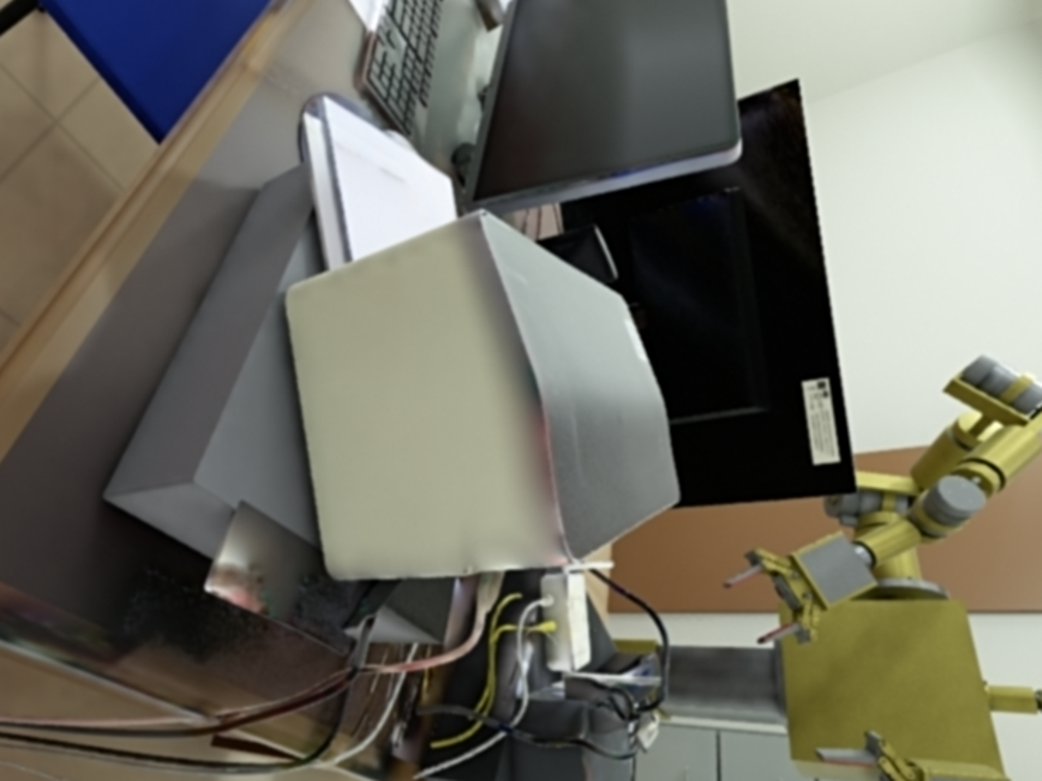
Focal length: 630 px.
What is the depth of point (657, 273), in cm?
101.7
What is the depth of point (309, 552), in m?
0.461
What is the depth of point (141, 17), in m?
0.882
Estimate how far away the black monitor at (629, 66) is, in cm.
84.2
